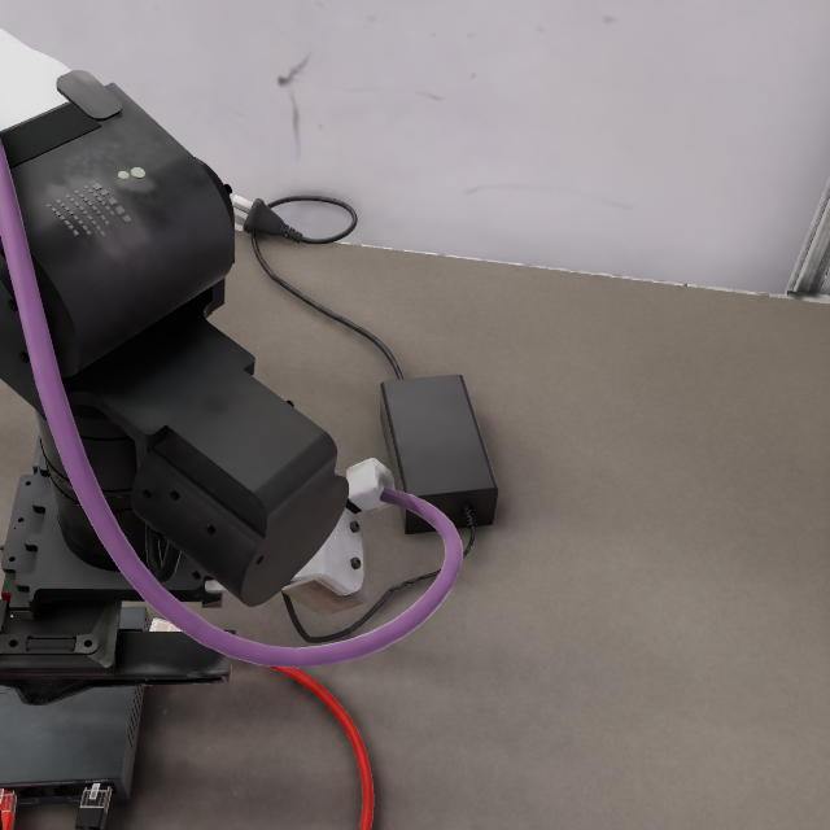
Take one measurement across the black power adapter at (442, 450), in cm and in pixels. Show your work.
Real size ≈ 6.6 cm
Edge pixels: (389, 463), (483, 442)
Apparent size = √((483 − 389)² + (463 − 442)²) = 96 px
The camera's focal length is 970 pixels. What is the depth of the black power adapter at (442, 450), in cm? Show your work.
Distance = focal length × real size / apparent size = 970 × 6.6 / 96 = 66.7 cm
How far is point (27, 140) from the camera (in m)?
0.293
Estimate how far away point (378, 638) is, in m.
0.325
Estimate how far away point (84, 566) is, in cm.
41.5
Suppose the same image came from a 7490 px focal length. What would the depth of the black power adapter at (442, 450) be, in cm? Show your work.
Distance = focal length × real size / apparent size = 7490 × 6.6 / 96 = 514.9 cm
